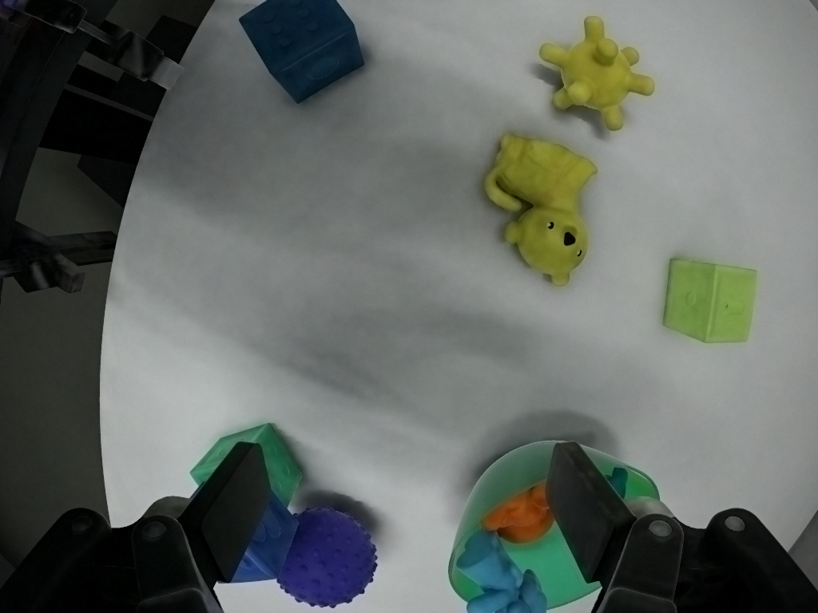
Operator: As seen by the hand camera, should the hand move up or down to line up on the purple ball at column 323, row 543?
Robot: To line up on the purple ball at column 323, row 543, the camera view shows the gripper should go down.
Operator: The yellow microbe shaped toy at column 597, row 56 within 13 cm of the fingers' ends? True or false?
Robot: false
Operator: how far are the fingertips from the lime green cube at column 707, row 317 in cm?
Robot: The distance separating the lime green cube at column 707, row 317 from the fingertips is 22.1 cm.
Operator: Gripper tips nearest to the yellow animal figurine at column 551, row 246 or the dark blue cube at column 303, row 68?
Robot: The hand is nearer to either the yellow animal figurine at column 551, row 246 or the dark blue cube at column 303, row 68, and that one is the yellow animal figurine.
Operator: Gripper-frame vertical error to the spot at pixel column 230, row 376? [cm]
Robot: The up/down move of the end effector in its own frame that lines it up with the spot at pixel column 230, row 376 is 3.4 cm down.
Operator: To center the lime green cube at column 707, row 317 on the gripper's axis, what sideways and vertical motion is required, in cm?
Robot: The alignment correction needed for the lime green cube at column 707, row 317 in the end effector's frame is 20.2 cm right and 2.3 cm up.
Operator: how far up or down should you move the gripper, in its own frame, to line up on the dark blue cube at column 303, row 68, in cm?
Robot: The up/down offset of the dark blue cube at column 303, row 68 from the tool axis, in the end effector's frame, is 17.1 cm up.
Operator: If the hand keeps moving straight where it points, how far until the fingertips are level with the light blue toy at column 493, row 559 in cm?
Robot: Along the tool axis, the light blue toy at column 493, row 559 sits beyond the tool tip by 5.2 cm.
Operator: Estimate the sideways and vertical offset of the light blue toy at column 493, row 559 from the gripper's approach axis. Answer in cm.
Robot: In the end effector's frame, pointing the fingers straight at the light blue toy at column 493, row 559 calls for a shift of 5.2 cm right and 12.2 cm down.
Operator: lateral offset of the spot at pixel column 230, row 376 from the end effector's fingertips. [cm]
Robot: The sideways correction needed to align the end effector with the spot at pixel column 230, row 376 is 13.6 cm left.
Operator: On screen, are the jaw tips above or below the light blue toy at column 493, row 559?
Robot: The jaw tips appear above the light blue toy at column 493, row 559 in the photo.
